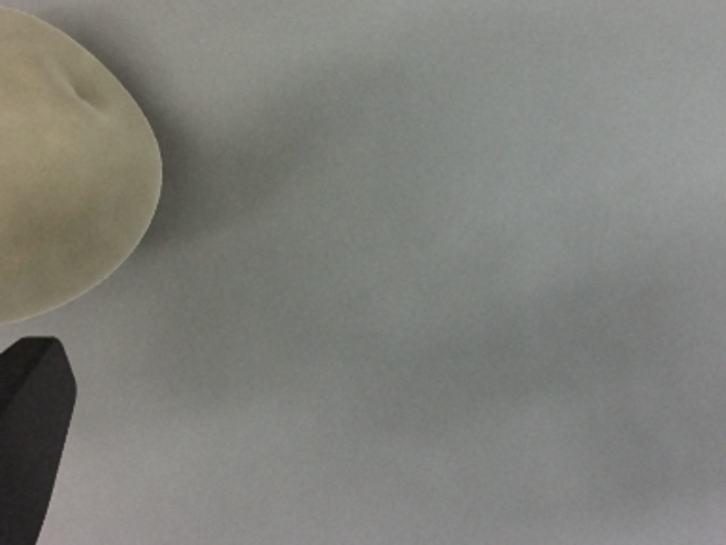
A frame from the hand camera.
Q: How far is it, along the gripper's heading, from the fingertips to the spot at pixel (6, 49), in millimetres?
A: 82
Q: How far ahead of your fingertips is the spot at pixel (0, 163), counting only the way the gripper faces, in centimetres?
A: 6.1
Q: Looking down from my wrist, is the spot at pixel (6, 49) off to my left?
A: Yes
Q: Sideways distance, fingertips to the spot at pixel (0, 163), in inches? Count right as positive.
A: -3.2
